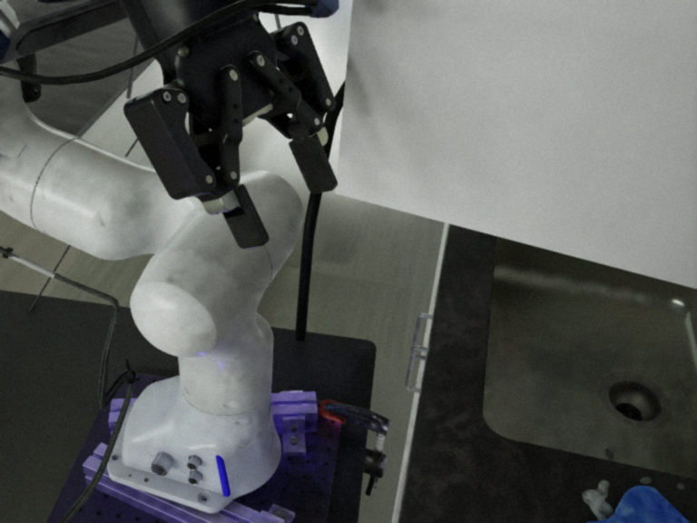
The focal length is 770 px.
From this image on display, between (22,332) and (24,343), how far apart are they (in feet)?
0.086

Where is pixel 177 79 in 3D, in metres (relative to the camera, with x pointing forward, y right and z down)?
(0.415, -0.092, -0.098)

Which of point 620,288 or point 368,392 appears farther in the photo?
point 620,288

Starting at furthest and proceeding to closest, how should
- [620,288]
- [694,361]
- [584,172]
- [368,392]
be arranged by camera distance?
[620,288] → [694,361] → [368,392] → [584,172]

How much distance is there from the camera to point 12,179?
0.784 metres

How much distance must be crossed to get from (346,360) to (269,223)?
505mm

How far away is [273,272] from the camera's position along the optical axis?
0.808 meters

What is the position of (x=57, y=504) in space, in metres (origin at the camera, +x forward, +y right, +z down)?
(0.999, -0.378, 0.316)

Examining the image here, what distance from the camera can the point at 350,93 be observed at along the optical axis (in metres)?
0.547

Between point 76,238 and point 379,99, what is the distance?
1.321ft

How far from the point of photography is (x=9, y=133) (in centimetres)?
78.8

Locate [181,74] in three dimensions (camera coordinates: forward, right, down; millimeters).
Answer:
(414, -90, -101)

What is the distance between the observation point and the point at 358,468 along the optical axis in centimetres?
109.7

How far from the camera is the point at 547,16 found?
472 mm

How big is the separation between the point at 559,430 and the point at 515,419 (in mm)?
70

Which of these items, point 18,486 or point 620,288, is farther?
point 620,288

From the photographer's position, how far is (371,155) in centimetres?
57.2

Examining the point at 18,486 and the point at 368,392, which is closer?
the point at 18,486

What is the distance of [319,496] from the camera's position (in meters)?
1.042

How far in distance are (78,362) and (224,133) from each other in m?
0.885

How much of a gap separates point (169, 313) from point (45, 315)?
667 mm

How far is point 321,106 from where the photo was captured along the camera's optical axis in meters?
0.496

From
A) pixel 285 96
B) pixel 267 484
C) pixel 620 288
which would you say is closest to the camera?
pixel 285 96
